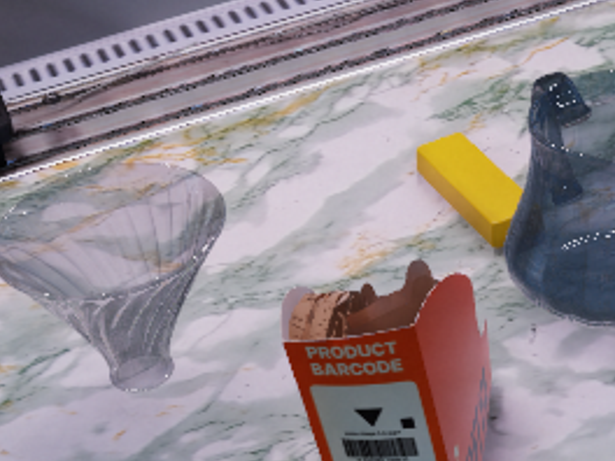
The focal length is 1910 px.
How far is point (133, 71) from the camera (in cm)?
117.2
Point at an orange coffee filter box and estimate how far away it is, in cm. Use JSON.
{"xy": [420, 394], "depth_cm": 74.5}
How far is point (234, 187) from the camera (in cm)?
105.0
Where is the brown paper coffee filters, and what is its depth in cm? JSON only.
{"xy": [366, 317], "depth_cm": 75.3}
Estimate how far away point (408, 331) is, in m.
0.73
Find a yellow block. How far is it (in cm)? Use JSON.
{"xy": [499, 194], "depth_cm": 97.6}
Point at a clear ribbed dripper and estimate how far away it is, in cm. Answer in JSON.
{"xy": [117, 275], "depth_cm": 91.9}
